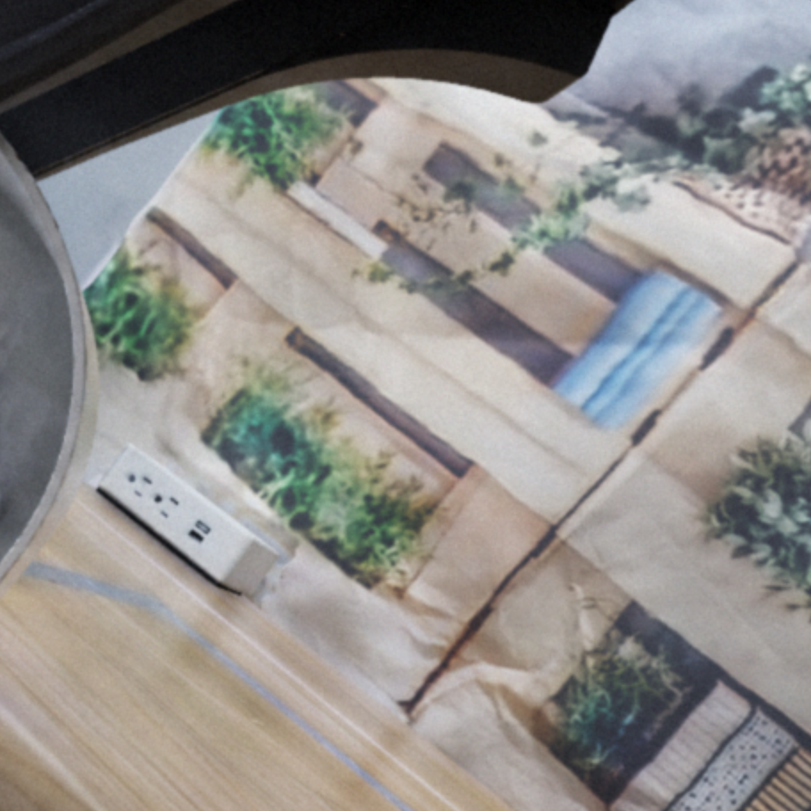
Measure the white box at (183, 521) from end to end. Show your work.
True size ≈ 15.3 cm
Opposite edges: (110, 466), (261, 580)
Size in pixels = √((261 - 110)² + (580 - 466)²) = 189 px
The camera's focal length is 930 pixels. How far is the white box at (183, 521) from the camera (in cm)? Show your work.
Depth = focal length × true size / size in pixels = 930 × 15.3 / 189 = 75.3 cm
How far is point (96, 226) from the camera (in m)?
1.815
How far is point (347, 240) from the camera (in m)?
0.798
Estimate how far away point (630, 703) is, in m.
0.657
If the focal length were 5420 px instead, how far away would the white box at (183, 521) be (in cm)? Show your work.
Depth = focal length × true size / size in pixels = 5420 × 15.3 / 189 = 438.8 cm
